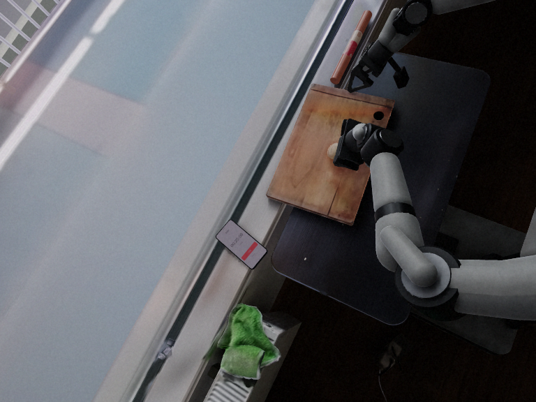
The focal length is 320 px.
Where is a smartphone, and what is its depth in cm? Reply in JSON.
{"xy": [250, 255], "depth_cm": 90.6}
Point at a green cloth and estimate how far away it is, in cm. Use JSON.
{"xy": [240, 348], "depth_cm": 81.1}
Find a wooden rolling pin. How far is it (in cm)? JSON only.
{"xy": [342, 67], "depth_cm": 101.1}
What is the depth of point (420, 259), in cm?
41.0
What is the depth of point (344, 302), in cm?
82.6
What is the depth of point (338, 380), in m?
1.377
